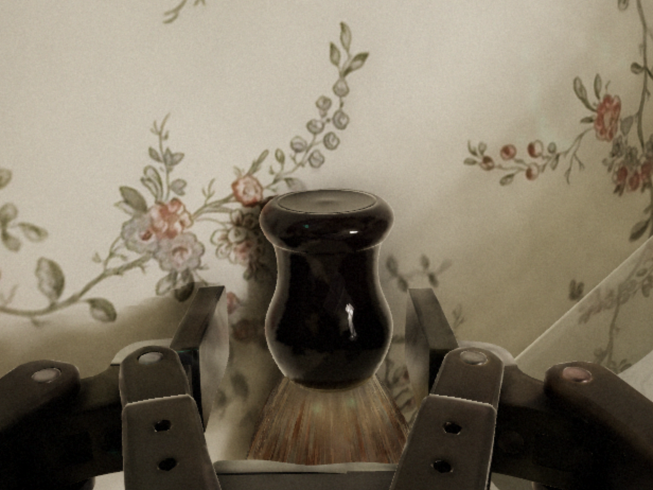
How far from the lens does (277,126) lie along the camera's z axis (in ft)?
0.54

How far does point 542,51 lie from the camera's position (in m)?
0.18

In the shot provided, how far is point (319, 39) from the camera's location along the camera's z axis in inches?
6.13

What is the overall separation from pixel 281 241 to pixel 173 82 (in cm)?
4.8

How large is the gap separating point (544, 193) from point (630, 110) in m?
0.04

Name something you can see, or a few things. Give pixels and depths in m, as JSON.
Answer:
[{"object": "shaving brush", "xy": [348, 422], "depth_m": 0.166}]

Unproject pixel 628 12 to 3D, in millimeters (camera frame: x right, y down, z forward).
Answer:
(102, -78, 201)

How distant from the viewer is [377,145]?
17.5cm

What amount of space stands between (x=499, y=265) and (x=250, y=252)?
85 millimetres

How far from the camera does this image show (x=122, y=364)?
0.381 ft

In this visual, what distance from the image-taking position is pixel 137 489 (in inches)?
3.06

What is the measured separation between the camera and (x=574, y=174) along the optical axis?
197mm

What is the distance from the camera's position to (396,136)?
175 millimetres

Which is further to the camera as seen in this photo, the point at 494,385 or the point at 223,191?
the point at 223,191

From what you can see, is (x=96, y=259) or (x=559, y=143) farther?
(x=559, y=143)

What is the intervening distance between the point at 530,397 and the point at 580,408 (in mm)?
11

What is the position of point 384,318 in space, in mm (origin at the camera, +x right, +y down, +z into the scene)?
(16, 20, 164)
